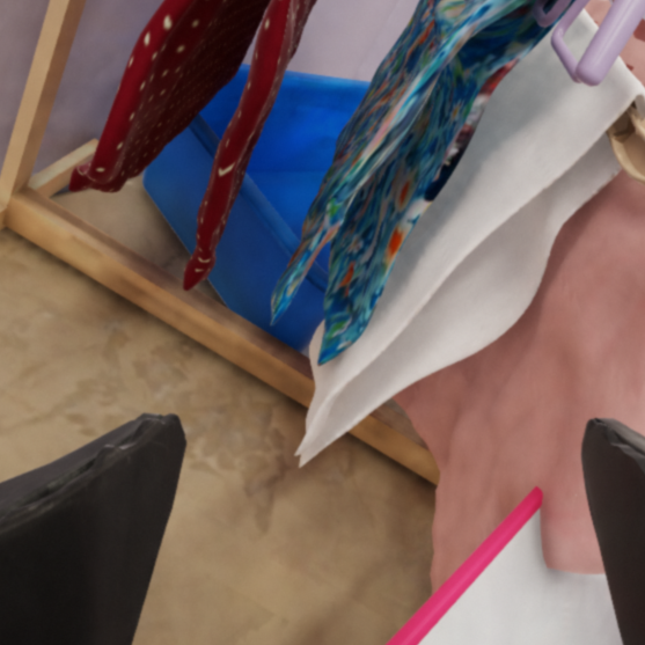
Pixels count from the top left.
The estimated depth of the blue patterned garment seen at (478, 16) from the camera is 25.5 centimetres.
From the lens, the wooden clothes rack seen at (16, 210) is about 53.9 centimetres away.
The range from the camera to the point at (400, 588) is 51.4 centimetres.
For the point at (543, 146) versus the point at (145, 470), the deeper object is the point at (543, 146).
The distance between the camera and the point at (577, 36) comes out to 33.4 centimetres.
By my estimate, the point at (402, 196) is 35.6 centimetres from the camera.
